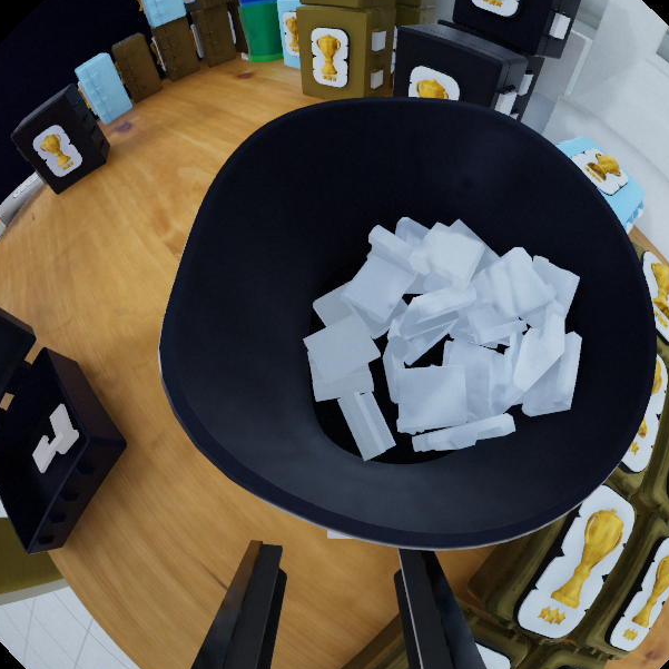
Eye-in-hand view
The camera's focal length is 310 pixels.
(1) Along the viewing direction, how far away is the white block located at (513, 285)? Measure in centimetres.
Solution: 7.6 centimetres.
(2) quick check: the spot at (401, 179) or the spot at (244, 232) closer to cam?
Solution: The spot at (244, 232).
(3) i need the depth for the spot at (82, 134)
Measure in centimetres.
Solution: 23.4 centimetres.
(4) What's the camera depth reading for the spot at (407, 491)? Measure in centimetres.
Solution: 6.0 centimetres.
